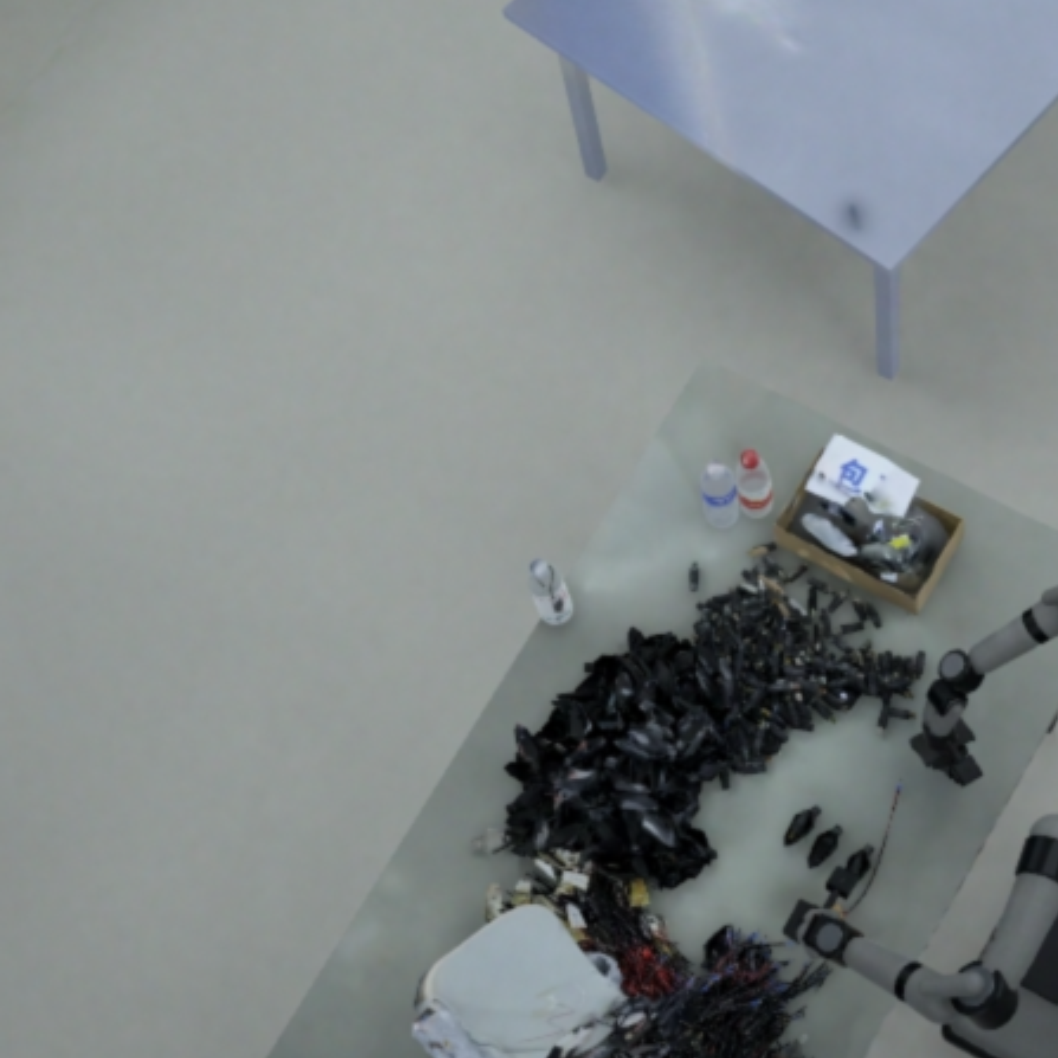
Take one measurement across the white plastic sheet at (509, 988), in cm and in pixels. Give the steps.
Physical span ≈ 27.2 cm
Endpoints: (465, 940), (572, 1057)
Apparent span = √((572 - 465)² + (1057 - 940)²) = 159 px
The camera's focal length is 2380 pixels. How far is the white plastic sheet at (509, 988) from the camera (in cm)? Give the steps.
Distance = focal length × physical span / apparent span = 2380 × 27.2 / 159 = 407.1 cm
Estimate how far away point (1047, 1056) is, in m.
4.685
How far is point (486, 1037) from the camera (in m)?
4.069
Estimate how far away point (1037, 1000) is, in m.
4.734
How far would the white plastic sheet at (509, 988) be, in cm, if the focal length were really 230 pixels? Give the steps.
Distance = focal length × physical span / apparent span = 230 × 27.2 / 159 = 39.3 cm
